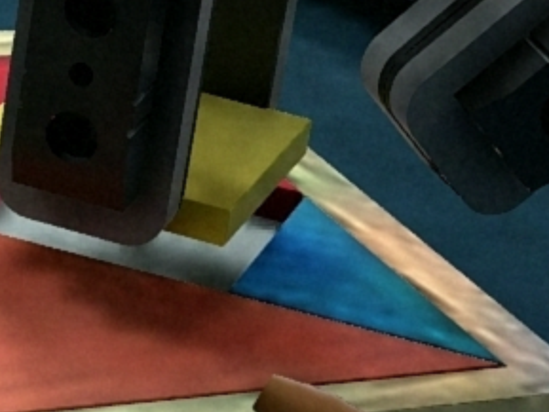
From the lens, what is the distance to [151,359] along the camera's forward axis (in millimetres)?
477

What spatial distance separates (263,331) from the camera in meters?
0.49

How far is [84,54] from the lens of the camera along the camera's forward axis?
466 millimetres

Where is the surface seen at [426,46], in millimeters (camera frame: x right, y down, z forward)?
(17, -18, 459)

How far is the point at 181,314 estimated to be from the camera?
0.49 meters

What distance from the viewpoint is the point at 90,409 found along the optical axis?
0.46 m

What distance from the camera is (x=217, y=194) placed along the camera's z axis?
19.13 inches

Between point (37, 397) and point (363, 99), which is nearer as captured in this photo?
point (37, 397)

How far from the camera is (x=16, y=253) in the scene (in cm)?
50.0

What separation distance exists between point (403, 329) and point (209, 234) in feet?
0.10

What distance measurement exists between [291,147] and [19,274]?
0.04 m

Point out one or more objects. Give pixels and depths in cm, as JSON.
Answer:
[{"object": "orange triangle tile", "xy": [107, 335], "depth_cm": 48.2}, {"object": "blue triangle tile", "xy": [304, 272], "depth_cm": 50.8}]

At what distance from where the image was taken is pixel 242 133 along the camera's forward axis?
1.657ft

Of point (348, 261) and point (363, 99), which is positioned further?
point (363, 99)

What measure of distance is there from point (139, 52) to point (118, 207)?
2.1cm

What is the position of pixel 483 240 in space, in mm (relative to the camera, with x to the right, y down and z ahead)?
(29, 5, 549)
